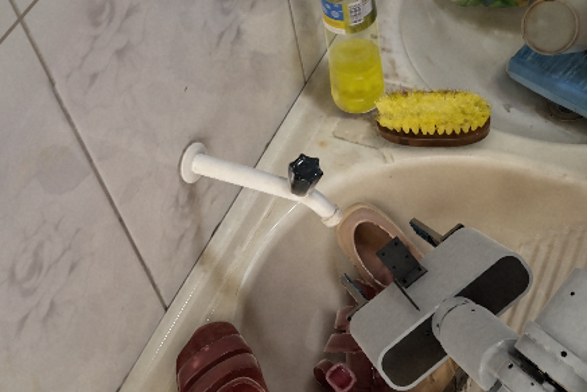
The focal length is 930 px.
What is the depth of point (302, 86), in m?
1.068
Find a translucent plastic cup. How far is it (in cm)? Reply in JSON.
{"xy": [564, 11], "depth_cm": 113.6}
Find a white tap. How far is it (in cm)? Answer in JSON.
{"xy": [190, 162], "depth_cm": 86.7}
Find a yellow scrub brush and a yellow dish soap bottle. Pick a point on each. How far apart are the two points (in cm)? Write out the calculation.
Yellow scrub brush: at (473, 116), depth ≈ 99.4 cm
Yellow dish soap bottle: at (341, 22), depth ≈ 96.7 cm
Offset in the image plane ≈ 17.4 cm
Depth offset = 99.4 − 96.7 = 2.7 cm
Distance = √(offset in the image plane² + depth offset²) = √(17.4² + 2.7²) = 17.6 cm
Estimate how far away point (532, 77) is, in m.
1.229
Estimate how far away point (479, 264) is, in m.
0.829
